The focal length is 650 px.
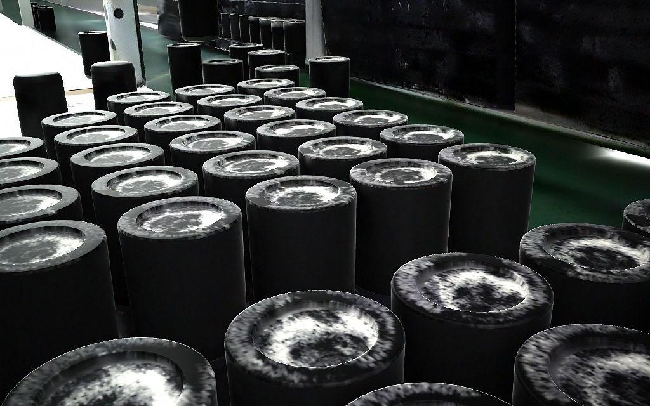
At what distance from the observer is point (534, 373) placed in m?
0.20

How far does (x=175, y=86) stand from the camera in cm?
120.7

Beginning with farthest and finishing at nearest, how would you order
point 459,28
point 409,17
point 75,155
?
point 409,17 → point 459,28 → point 75,155

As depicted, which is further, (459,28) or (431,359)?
(459,28)

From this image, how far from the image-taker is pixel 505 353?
0.23 meters

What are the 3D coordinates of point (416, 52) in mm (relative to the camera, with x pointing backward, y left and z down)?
(-1137, -159, -262)

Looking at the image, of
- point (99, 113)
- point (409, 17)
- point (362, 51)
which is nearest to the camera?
point (99, 113)

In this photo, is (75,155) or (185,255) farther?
(75,155)

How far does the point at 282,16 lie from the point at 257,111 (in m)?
1.10

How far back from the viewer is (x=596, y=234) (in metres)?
0.30

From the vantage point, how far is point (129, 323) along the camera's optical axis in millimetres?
360

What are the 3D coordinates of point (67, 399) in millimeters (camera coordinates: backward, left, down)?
(-193, 76, 58)

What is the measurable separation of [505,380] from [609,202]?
47.1 centimetres

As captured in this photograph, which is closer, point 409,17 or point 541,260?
point 541,260

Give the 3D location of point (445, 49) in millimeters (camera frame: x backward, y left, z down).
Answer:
(-1068, -197, -252)

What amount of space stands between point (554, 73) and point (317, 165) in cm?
59.4

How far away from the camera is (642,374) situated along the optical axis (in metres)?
0.20

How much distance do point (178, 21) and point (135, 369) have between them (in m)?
2.08

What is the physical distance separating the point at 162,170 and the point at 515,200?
0.721ft

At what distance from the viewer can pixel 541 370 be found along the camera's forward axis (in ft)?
0.65

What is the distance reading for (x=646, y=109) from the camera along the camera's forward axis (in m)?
0.78

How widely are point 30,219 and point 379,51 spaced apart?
0.98 meters

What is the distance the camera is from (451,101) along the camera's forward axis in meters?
1.09
